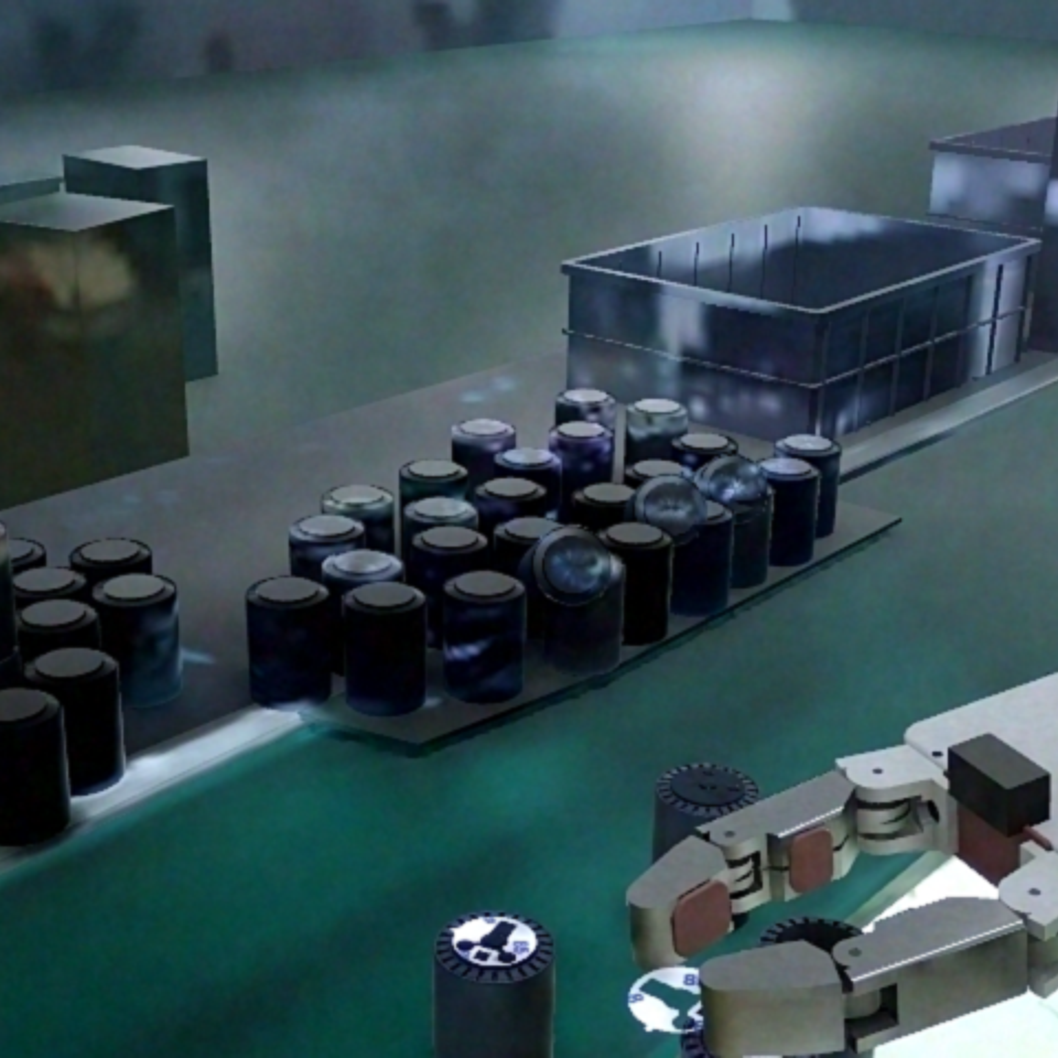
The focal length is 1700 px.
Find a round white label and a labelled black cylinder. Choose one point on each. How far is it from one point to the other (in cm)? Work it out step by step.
Round white label: at (644, 1012), depth ≈ 68.9 cm
Labelled black cylinder: at (479, 1015), depth ≈ 82.0 cm
Gap across the image ≈ 7.8 cm
Depth gap = 82.0 − 68.9 = 13.1 cm
Total distance = √(gap across the image² + depth gap²) = √(7.8² + 13.1²) = 15.2 cm
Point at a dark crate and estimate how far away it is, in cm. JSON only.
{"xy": [922, 305], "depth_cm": 189.0}
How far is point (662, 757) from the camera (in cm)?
118.9
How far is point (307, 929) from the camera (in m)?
0.993
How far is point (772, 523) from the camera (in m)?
1.470
